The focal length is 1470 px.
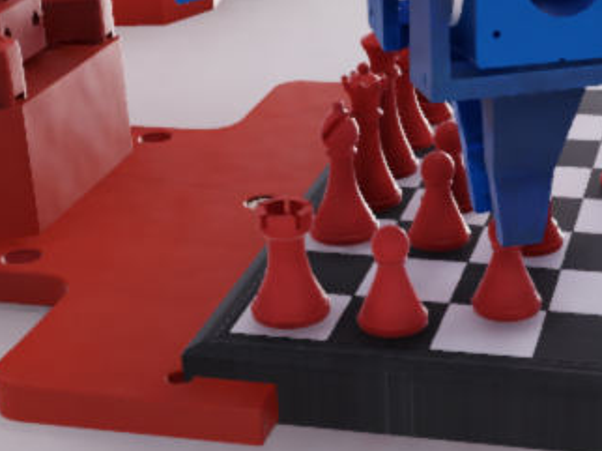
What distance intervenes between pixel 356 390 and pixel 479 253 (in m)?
0.059

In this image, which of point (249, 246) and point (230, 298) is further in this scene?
point (249, 246)

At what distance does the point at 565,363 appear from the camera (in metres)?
0.292

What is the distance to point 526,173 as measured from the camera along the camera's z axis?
0.293 meters

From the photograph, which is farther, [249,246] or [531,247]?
[249,246]

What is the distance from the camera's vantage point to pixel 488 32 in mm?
261

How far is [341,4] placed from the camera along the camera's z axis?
2.049 ft

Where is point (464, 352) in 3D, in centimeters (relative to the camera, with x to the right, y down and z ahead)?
(3.3, 2.6, 29.9)

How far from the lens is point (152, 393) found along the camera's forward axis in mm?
305

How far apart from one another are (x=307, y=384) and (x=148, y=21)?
32.9 centimetres

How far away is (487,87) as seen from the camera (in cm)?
26.5

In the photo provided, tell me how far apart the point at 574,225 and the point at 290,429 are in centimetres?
9.4

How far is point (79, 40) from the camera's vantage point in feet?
1.379

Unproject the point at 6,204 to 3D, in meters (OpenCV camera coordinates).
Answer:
(-0.074, -0.005, 0.381)

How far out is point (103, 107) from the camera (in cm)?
41.9

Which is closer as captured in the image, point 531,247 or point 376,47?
point 531,247

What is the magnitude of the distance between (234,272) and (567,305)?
0.085m
